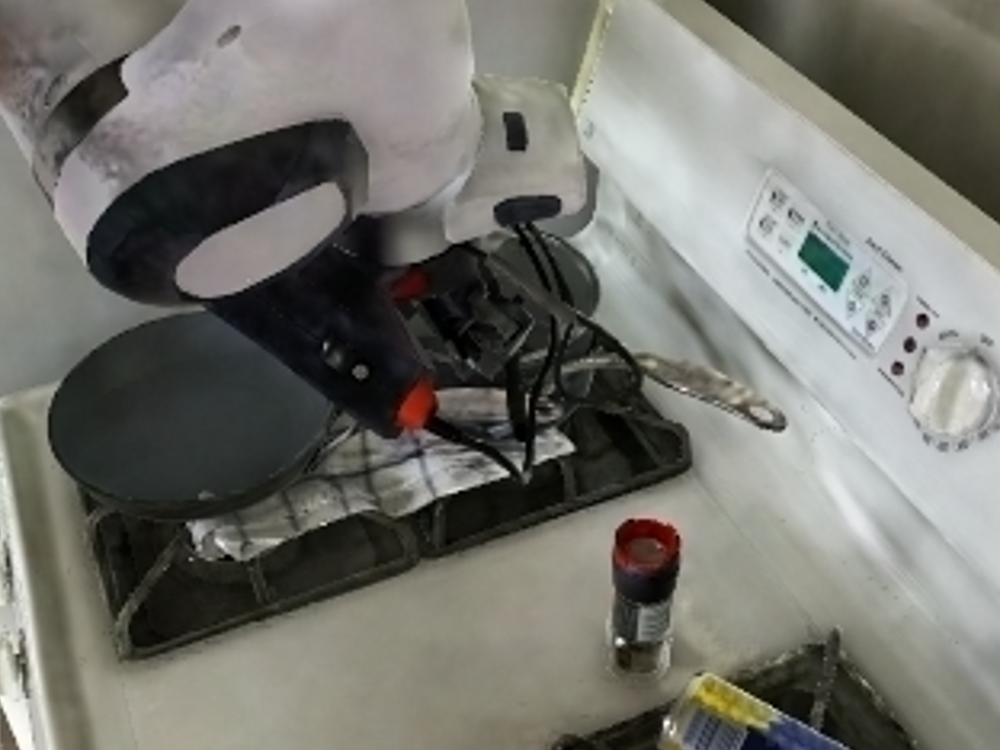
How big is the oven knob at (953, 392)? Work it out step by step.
Actual size ≈ 5.2 cm
Endpoints: (949, 435), (959, 343)
Size in the image = sqrt((959 - 949)^2 + (435 - 343)^2) = 93 px
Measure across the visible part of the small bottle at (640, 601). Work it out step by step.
Actual size ≈ 3.7 cm
Endpoints: (612, 599), (673, 605)
Size in the image = sqrt((673 - 612)^2 + (605 - 599)^2) = 61 px
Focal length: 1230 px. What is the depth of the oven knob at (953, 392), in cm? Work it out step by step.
Distance from the camera = focal length * actual size / size in the image = 1230 * 5.2 / 93 = 68.8 cm
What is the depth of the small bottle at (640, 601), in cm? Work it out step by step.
Distance from the camera = focal length * actual size / size in the image = 1230 * 3.7 / 61 = 74.6 cm
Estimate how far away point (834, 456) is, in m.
0.880
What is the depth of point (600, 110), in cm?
102.3
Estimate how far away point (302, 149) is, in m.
0.443
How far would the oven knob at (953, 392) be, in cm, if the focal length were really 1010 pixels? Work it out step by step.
Distance from the camera = focal length * actual size / size in the image = 1010 * 5.2 / 93 = 56.5 cm
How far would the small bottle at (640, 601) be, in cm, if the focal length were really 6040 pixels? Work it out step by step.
Distance from the camera = focal length * actual size / size in the image = 6040 * 3.7 / 61 = 366.4 cm
